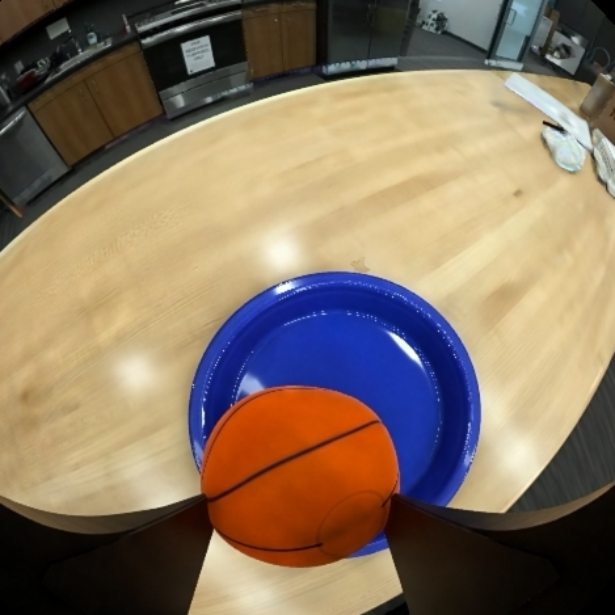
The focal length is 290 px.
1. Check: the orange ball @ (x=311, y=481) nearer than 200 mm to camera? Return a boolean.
True
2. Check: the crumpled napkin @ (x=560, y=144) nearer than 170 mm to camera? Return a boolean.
False
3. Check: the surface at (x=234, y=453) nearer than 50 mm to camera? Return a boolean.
False
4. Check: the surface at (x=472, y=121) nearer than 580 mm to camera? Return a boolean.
True
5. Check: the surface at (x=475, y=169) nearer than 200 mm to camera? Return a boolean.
False
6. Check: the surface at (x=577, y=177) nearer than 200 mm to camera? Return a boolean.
False
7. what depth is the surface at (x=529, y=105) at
Approx. 428 mm
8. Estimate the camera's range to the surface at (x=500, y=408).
Approx. 211 mm
